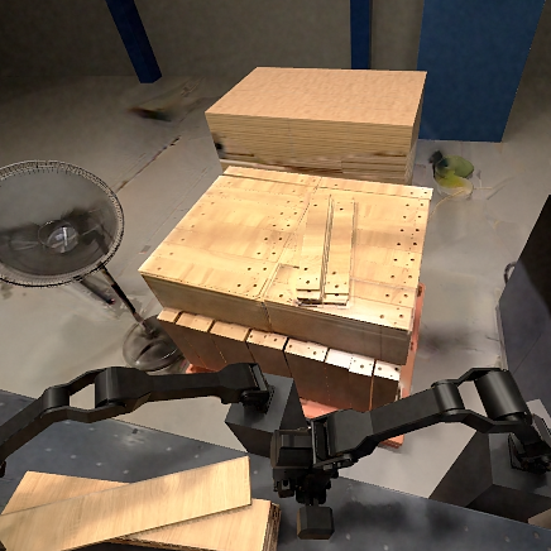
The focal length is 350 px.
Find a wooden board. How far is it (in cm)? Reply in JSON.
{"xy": [177, 507], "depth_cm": 71.7}
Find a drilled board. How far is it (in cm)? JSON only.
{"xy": [315, 228], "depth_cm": 149.4}
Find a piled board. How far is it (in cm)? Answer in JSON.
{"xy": [287, 211], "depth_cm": 168.0}
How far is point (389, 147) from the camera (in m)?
1.871
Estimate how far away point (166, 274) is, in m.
1.461
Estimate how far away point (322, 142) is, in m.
1.968
